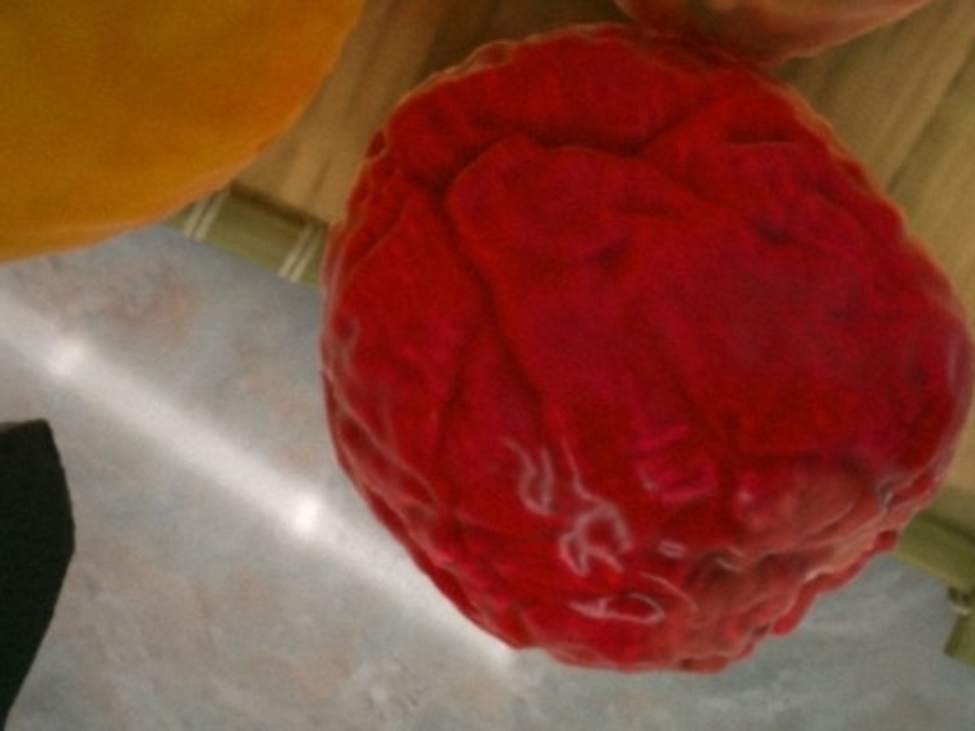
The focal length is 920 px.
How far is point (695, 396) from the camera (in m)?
0.073
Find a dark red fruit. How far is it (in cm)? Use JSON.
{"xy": [550, 313], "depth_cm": 7.5}
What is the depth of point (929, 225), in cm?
13.8
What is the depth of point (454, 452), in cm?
7.7
